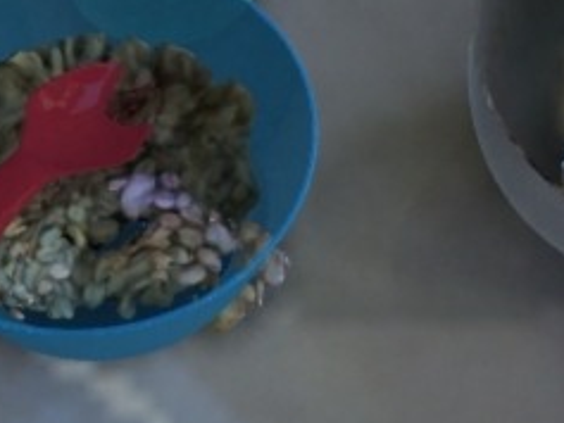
pixel (512,324) depth (from camera)	30.7 centimetres.
the red utensil at (72,136) depth value	31.1 centimetres.
camera range to pixel (322,341)	30.0 centimetres.
pixel (334,13) depth value	36.3 centimetres.
pixel (512,324) / the red utensil at (72,136) distance	13.8 centimetres.
proximity winner pixel (439,70) vs pixel (94,381)	Pixel (94,381).
real distance pixel (94,381) to pixel (439,70)	15.1 centimetres.
Distance (pixel (422,20), pixel (322,341))	12.3 centimetres.
